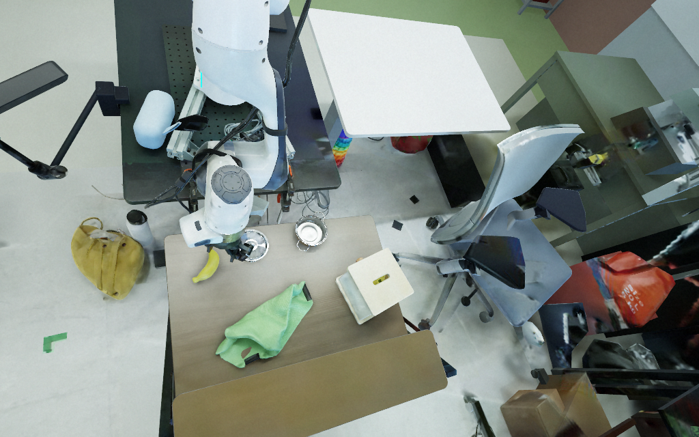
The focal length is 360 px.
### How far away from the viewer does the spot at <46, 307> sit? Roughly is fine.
~1.39 m

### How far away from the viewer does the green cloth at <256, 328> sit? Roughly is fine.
~0.92 m

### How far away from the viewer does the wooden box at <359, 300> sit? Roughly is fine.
~1.00 m

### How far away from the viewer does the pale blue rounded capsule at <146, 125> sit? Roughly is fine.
~0.92 m

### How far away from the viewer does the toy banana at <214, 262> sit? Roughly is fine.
~0.95 m

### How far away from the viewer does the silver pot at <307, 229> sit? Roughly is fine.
~1.11 m

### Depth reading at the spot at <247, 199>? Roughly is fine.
~0.65 m

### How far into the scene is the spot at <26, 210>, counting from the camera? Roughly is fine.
~1.50 m

